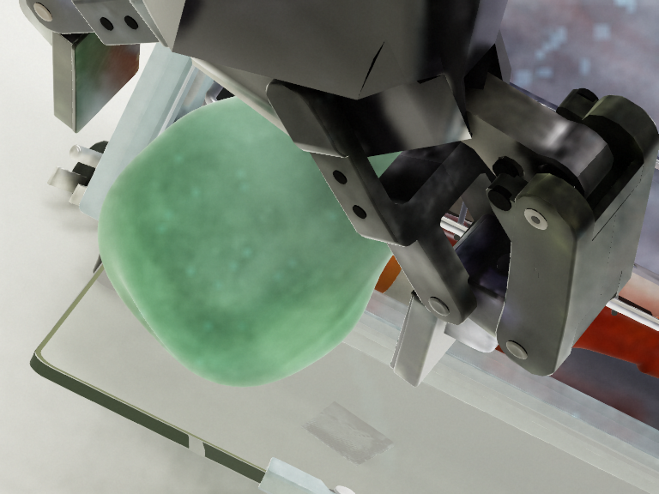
1. Does the spot at (268, 232) appear deeper in the image than the spot at (113, 172)? (yes/no)
no
2. Does the spot at (244, 87) appear deeper in the image than the spot at (631, 309)? (yes/no)
no
3. Does the spot at (519, 42) appear deeper in the image than the spot at (227, 171)? (yes/no)
yes
4. I want to know how far the spot at (227, 171) is from the spot at (113, 172). [cm] No need to be exact.
13 cm
5. The spot at (222, 144) is less than 100 cm from camera, true? (yes/no)
yes
